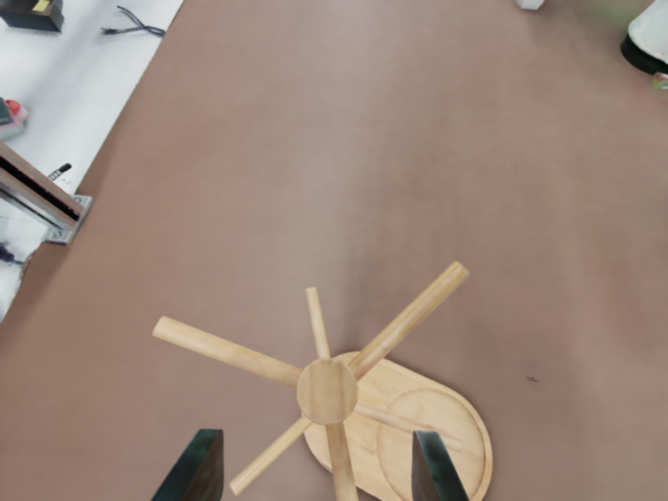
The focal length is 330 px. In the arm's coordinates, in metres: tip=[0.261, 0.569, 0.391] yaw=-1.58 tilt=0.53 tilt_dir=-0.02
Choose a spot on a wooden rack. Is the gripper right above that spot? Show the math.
Wooden rack: pixel (361, 413)
Spot straight below the gripper: (328, 416)
Error right in the picture ≈ 0.026 m
Error up in the picture ≈ 0.007 m
Picture right, in the arm's axes = (cos(yaw), sin(yaw)) = (cos(-1.58), sin(-1.58)) = (-0.009, -1.000)
Picture up, in the arm's axes = (-sin(yaw), cos(yaw)) = (1.000, -0.009)
Move = error right * picture right + error up * picture up = 0.026 * (-0.009, -1.000) + 0.007 * (1.000, -0.009) = (0.007, -0.026) m
Goal = tip + move = (0.261, 0.569) + (0.007, -0.026) = (0.268, 0.543) m
Length of the move = sqrt(0.007^2 + (-0.026)^2) = 0.027 m
Lined up (within 0.02 m)? 0.027 >= 0.02, so no
